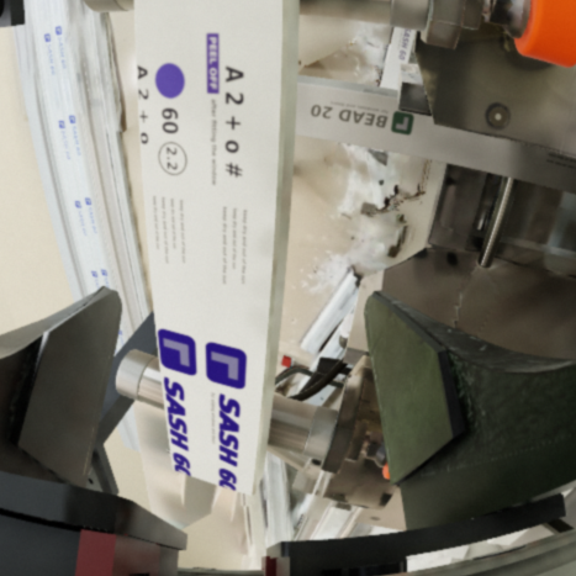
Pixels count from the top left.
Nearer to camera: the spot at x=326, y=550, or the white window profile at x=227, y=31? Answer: The spot at x=326, y=550, by the look of it.
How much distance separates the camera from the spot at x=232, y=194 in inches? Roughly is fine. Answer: Maybe 6 inches.
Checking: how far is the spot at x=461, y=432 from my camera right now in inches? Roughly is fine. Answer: Around 3 inches.
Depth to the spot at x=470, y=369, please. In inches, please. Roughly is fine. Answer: The spot at x=470, y=369 sits about 3 inches away.
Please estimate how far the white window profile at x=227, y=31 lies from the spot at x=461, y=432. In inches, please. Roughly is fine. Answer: roughly 5 inches
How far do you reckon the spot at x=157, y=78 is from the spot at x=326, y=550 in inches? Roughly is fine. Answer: Around 6 inches.
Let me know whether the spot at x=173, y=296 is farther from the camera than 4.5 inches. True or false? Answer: True.
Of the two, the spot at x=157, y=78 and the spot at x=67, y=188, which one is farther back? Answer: It's the spot at x=67, y=188.
